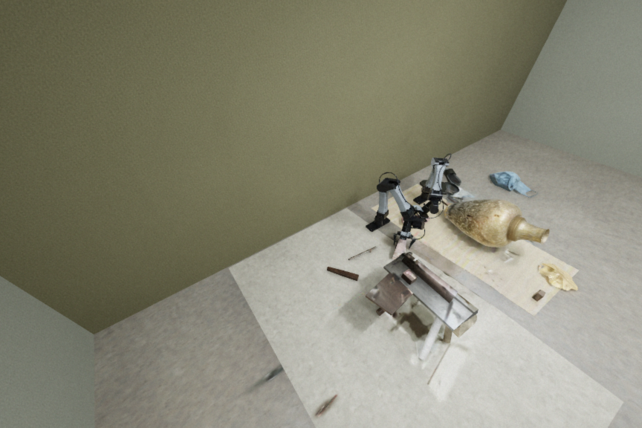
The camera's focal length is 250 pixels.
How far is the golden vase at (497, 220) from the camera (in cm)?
162.5
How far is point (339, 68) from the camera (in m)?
1.357
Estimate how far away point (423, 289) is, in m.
1.312
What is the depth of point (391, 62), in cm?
151.8
